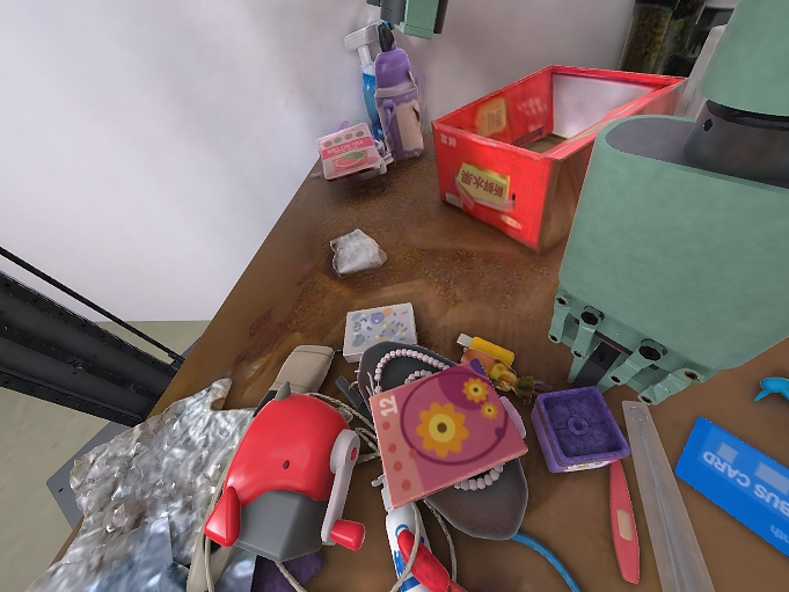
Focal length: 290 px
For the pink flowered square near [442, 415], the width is 0.09 metres.
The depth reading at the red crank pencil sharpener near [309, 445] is 0.19 metres.
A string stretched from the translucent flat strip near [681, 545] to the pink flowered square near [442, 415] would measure 0.17 metres.
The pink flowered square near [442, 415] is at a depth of 0.20 metres.
